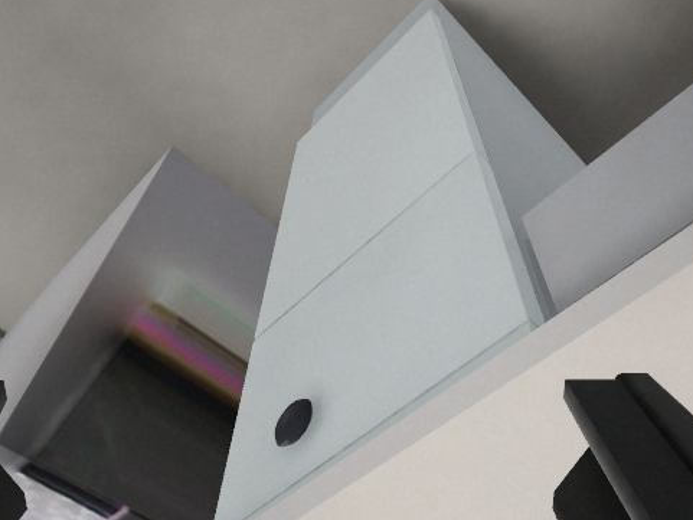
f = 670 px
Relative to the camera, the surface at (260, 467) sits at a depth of 0.389 metres.
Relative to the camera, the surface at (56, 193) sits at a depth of 1.064 metres.
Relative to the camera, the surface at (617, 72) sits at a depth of 0.933 metres.
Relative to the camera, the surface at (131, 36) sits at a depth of 0.930 metres.
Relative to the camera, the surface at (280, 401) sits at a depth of 0.424 metres.
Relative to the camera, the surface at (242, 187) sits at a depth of 1.049 metres.
